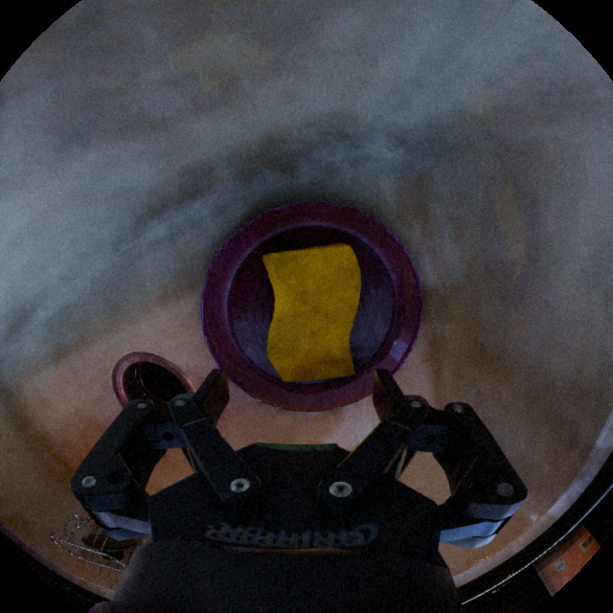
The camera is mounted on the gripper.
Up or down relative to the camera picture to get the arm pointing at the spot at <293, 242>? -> up
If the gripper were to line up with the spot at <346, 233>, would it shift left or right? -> right
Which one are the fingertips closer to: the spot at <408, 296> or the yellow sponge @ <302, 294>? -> yellow sponge @ <302, 294>
